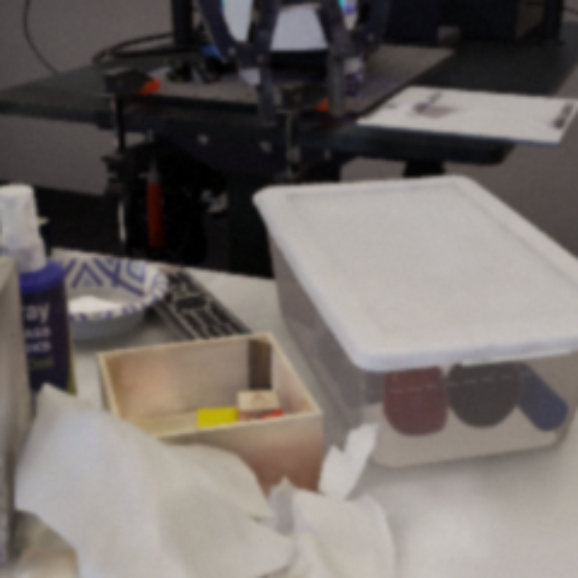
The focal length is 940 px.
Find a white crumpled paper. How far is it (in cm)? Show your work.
Location: (152, 506)
Edge pixels: (14, 472), (273, 570)
Size in the image = √((273 - 14)² + (570 - 472)²) = 277 px
True size ≈ 14.5 cm
Depth = focal length × true size / size in the image = 940 × 14.5 / 277 = 49.2 cm
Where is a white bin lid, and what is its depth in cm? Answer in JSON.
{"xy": [429, 273], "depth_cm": 68.2}
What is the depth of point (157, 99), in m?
1.03
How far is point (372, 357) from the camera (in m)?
0.56
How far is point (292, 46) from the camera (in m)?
1.05
